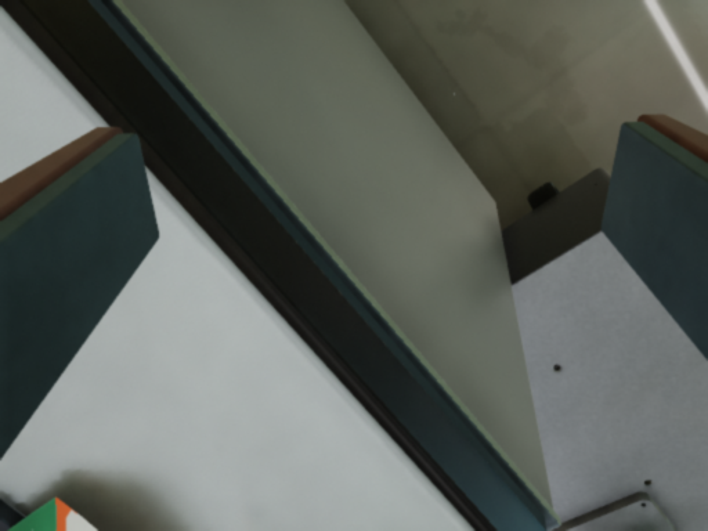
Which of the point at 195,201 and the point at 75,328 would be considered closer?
the point at 75,328

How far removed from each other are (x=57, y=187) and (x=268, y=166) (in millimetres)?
240

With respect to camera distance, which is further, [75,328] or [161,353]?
[161,353]

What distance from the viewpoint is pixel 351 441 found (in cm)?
26.2

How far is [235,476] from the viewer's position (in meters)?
0.283

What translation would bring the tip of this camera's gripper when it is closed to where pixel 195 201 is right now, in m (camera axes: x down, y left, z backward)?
(-0.005, 0.067, -0.118)

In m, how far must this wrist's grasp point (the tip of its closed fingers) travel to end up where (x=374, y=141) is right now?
0.425

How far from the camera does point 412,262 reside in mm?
415

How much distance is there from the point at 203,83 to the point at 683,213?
0.898ft

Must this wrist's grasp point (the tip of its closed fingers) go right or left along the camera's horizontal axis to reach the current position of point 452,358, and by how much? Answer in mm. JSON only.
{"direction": "right", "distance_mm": 59}

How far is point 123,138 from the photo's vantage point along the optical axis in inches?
3.58

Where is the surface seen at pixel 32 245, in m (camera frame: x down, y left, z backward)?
(-0.002, 0.036, -0.065)

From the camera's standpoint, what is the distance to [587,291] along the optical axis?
67.8 cm

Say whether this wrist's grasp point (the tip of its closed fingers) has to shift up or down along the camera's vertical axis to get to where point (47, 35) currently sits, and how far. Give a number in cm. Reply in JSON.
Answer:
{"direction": "up", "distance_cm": 6.4}

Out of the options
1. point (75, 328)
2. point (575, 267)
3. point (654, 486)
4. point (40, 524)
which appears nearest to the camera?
point (75, 328)

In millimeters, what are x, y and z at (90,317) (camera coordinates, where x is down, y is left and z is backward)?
(7, 36, -78)

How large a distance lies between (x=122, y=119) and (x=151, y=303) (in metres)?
0.079

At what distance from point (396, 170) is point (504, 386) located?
21.9 centimetres

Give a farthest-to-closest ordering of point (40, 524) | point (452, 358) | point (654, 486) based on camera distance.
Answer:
point (654, 486)
point (452, 358)
point (40, 524)

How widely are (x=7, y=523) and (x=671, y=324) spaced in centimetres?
67.5

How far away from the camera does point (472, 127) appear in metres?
1.007

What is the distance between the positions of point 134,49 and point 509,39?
0.806m

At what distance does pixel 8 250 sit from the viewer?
6.1cm

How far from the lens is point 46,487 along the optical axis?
1.017 feet

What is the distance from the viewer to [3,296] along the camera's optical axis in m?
0.060

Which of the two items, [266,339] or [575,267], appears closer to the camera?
[266,339]

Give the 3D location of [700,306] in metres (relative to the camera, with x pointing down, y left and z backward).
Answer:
(0.005, -0.043, -0.071)
